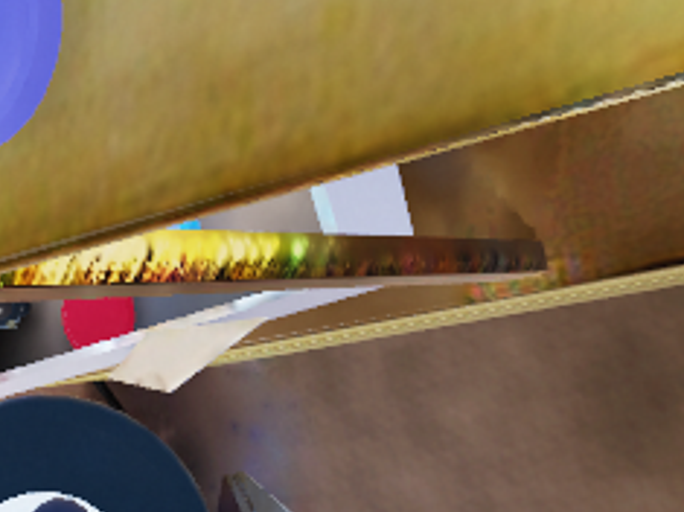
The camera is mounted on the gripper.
- farther from camera: pixel (27,417) than pixel (164,327)? True or false?
= false
- Looking at this photo, what's the depth of pixel (59,336), in inches? Just the number.
= 23.3
- distance camera pixel (53,449)
I need it in inches. Just the number.
= 5.8
- Tell me the distance between pixel (27,417) and pixel (146,475). I need it in inches. Just the number.
= 0.7
- Tell me which of pixel (382,176) and pixel (146,475) is more distant from the lens.
= pixel (382,176)
